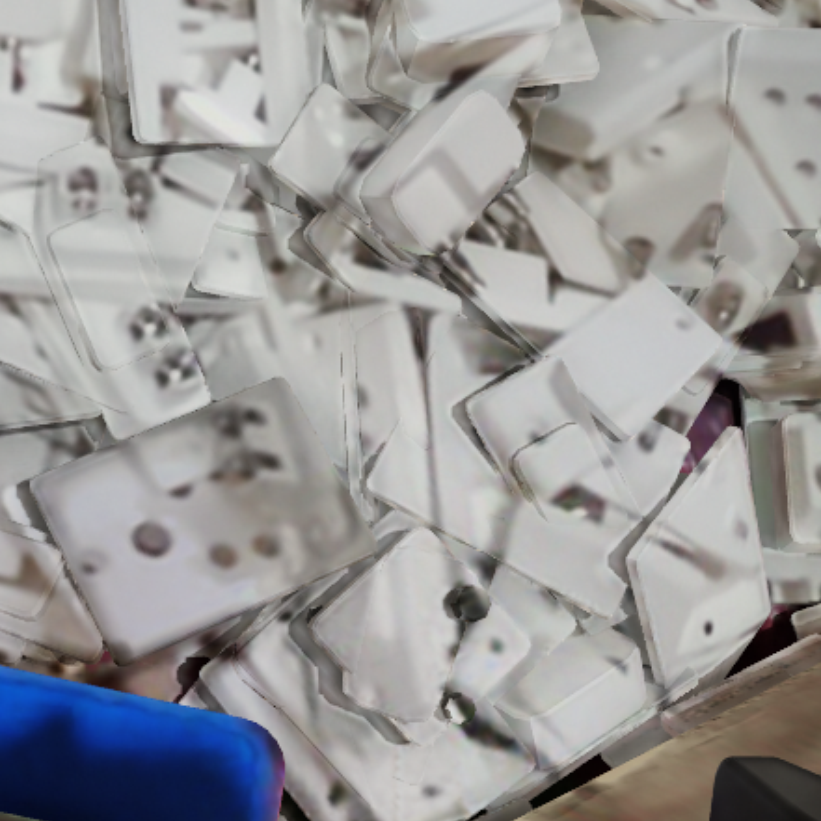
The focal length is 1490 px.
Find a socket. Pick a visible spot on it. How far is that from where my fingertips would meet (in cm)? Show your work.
Where the fingertips would meet: at (314, 820), depth ≈ 11.2 cm
Socket: at (144, 566), depth ≈ 28.7 cm
Forward = object depth − fingertip depth = 28.7 − 11.2 = 17.5 cm
Right of the fingertips ≈ -2.3 cm
Down from the fingertips ≈ -1.3 cm
Total distance = √(forward² + right² + down²) = √(17.5² + (-2.3)² + (-1.3)²) = 17.7 cm
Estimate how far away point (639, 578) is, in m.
0.296
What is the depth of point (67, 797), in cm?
25.7
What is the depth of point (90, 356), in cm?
29.4
